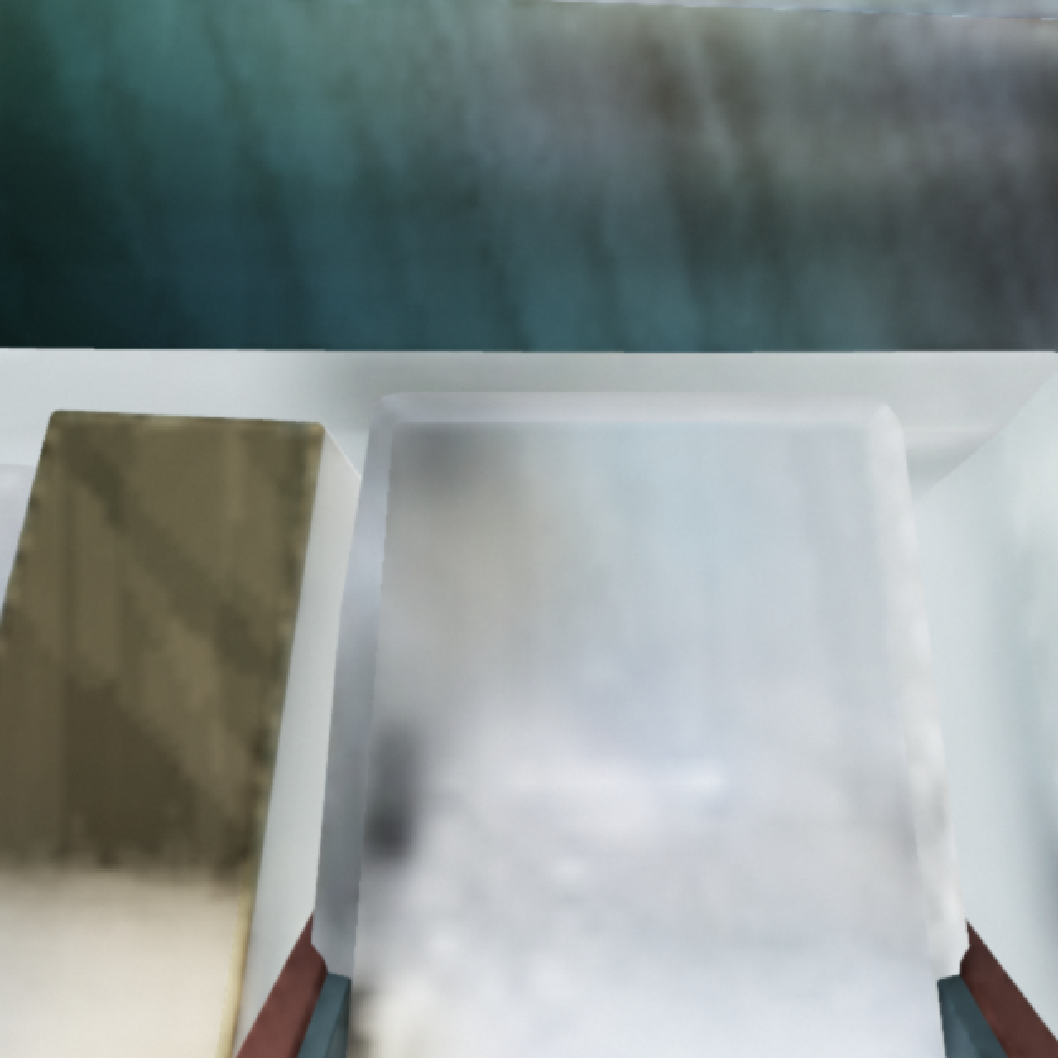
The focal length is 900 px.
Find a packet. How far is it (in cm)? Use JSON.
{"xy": [601, 712], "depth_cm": 11.3}
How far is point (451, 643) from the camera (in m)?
0.12
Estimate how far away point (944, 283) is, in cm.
28.0
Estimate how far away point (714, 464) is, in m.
0.12
